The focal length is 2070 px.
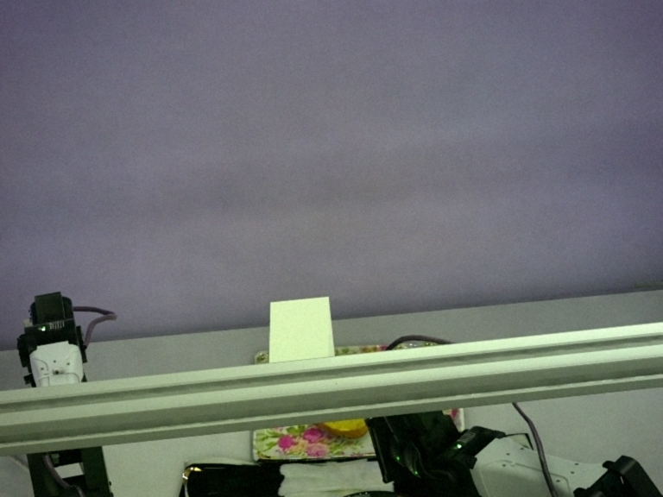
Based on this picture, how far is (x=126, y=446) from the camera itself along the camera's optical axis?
299.4 cm

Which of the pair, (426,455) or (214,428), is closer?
(214,428)

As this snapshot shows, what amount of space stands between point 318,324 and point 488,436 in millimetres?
736

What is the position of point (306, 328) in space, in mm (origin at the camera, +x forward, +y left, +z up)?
(1759, 22, -68)

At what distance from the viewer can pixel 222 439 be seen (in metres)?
2.993

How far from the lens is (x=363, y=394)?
1718 mm

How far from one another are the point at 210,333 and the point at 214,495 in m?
0.328

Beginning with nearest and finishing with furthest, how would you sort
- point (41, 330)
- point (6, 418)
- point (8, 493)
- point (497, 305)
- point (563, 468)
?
1. point (6, 418)
2. point (563, 468)
3. point (41, 330)
4. point (8, 493)
5. point (497, 305)

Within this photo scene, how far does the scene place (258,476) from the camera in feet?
9.555

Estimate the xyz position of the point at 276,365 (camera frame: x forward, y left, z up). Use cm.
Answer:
(173.6, 4.6, -9.8)

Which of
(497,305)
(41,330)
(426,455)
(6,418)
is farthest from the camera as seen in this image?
(497,305)

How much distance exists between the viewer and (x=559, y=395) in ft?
5.709

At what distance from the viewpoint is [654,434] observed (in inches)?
116.22

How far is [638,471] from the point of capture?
230.1 cm

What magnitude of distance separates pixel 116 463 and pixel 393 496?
411mm

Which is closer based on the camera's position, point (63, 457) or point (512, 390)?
point (512, 390)

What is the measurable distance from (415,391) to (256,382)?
13.3 cm

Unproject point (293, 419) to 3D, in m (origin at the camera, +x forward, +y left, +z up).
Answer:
(1.732, 0.031, -0.143)

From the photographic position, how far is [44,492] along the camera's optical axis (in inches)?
98.58

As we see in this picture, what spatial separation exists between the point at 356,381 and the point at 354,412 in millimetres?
31

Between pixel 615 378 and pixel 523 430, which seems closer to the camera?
pixel 615 378

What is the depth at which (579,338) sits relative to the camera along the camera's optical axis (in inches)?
68.39

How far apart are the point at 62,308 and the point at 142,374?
0.356 meters
